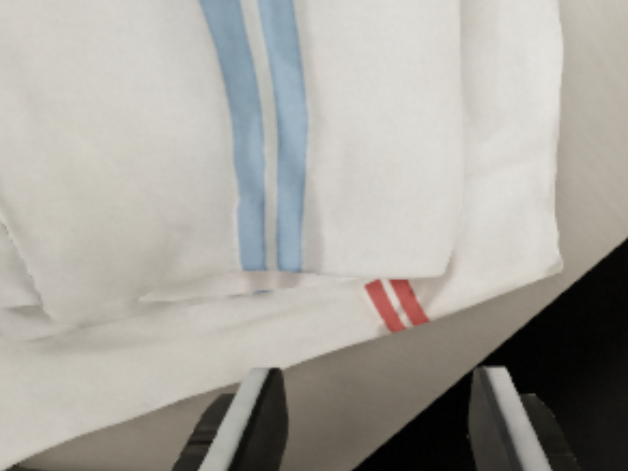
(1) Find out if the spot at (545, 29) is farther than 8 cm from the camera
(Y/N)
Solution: Y
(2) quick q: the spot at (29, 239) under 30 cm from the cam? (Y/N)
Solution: Y
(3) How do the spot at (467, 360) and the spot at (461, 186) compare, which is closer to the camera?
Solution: The spot at (461, 186)
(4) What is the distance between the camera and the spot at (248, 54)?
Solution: ~12.0 cm
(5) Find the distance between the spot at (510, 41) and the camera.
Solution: ~13.3 cm
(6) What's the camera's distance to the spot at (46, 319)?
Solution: ~17.8 cm
